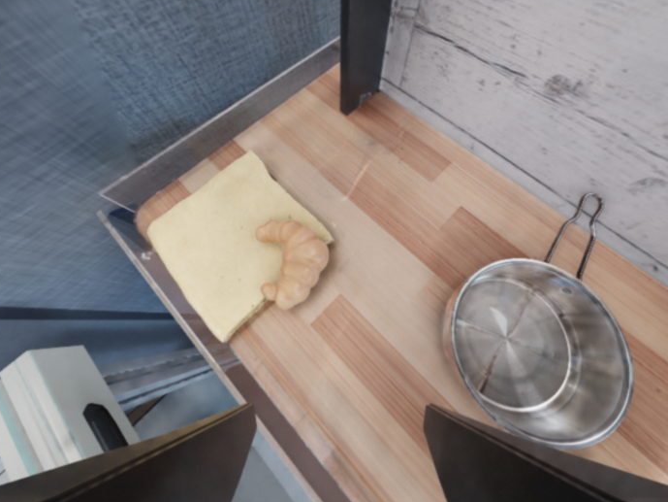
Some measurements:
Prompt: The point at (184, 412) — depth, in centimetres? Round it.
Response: about 46 cm

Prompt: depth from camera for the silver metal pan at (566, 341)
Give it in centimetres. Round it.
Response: about 16 cm

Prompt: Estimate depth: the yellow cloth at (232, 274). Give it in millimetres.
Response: about 172 mm

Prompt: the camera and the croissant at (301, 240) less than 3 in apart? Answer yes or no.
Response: no

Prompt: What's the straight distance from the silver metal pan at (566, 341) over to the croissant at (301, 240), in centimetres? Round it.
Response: about 19 cm

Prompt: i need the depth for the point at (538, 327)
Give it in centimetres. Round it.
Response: about 16 cm

